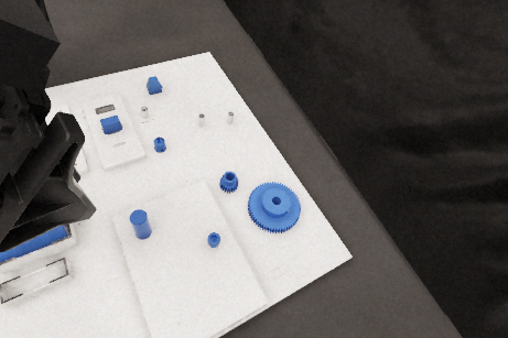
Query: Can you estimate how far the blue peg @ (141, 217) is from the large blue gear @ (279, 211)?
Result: approx. 14.6cm
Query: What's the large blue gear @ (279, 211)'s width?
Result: approx. 6.2cm
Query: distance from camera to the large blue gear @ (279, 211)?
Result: approx. 36.6cm
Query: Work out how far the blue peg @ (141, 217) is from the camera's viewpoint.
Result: approx. 31.0cm
